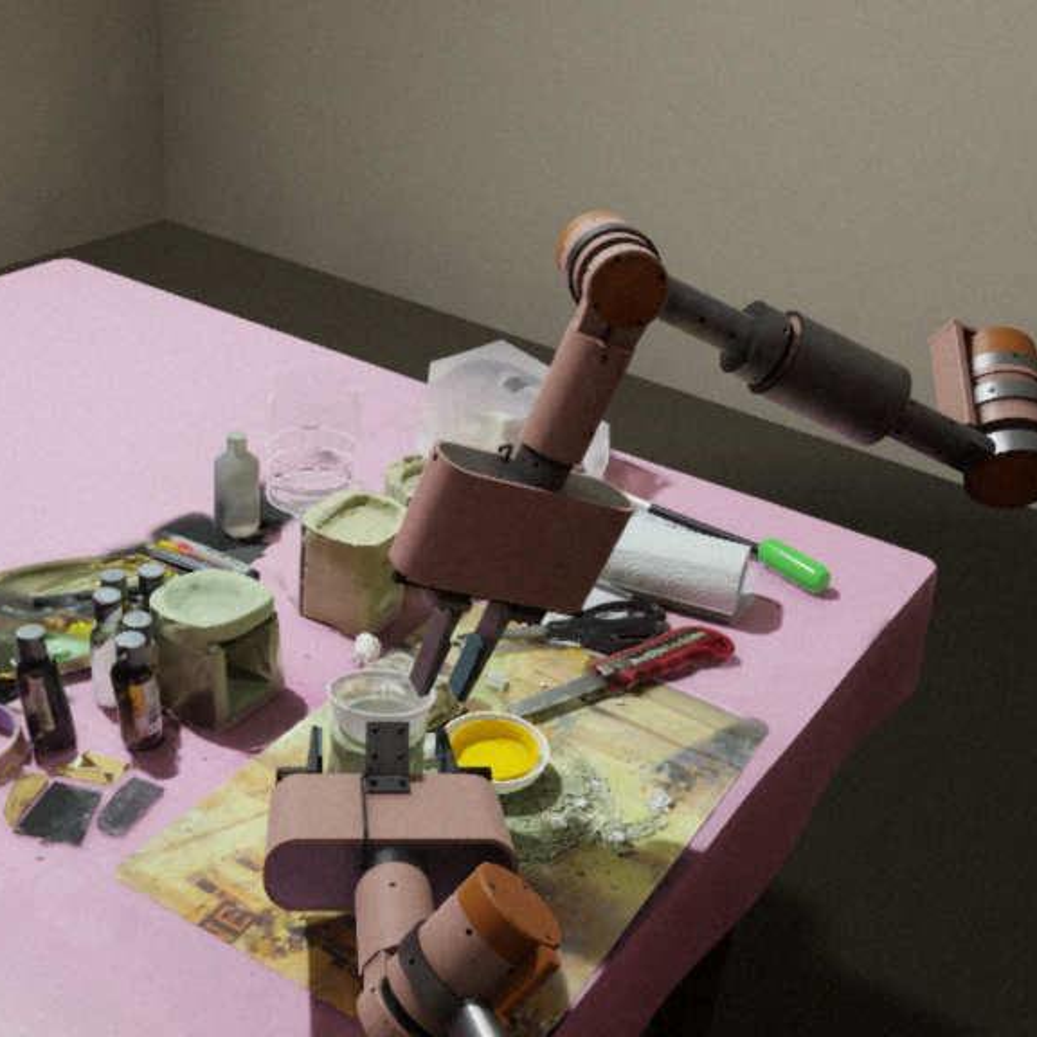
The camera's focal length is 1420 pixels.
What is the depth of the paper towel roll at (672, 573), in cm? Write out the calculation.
Physical size ≈ 6.4 cm
Edge pixels: (666, 599), (683, 529)
Size in pixels = √((683 − 666)² + (599 − 529)²) = 72 px
Distance from the camera = focal length × physical size / size in pixels = 1420 × 6.4 / 72 = 126.2 cm
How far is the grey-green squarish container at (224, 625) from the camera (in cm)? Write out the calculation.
Physical size ≈ 12.4 cm
Edge pixels: (207, 570), (227, 727)
Size in pixels = √((227 − 207)² + (727 − 570)²) = 158 px
Distance from the camera = focal length × physical size / size in pixels = 1420 × 12.4 / 158 = 111.4 cm
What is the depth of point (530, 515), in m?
0.89
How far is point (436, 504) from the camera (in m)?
0.87
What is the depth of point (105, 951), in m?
0.88
